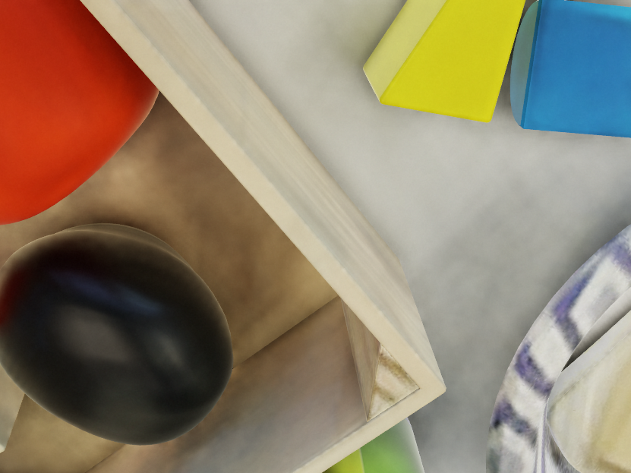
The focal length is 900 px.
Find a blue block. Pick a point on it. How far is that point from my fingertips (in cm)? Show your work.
Where the fingertips would meet: pixel (295, 383), depth ≈ 8.5 cm
Blue block: pixel (589, 45), depth ≈ 20.3 cm
Ahead = object depth − fingertip depth = 20.3 − 8.5 = 11.8 cm
Right of the fingertips ≈ 5.9 cm
Down from the fingertips ≈ -6.4 cm
Distance = √(ahead² + right² + down²) = √(11.8² + 5.9² + (-6.4)²) = 14.7 cm
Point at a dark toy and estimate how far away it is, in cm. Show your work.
Location: (92, 291)
Opposite edges: (24, 246), (200, 422)
Span in the image = √((200 − 24)² + (422 − 246)²) = 249 px
Actual span ≈ 5.3 cm
Distance from the camera = focal length × actual span ÷ span in the image = 900 × 5.3 ÷ 249 = 19.2 cm
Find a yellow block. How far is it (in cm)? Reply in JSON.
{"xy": [461, 77], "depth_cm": 18.8}
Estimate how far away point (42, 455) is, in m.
0.251
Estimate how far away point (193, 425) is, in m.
0.203
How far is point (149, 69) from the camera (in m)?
0.149
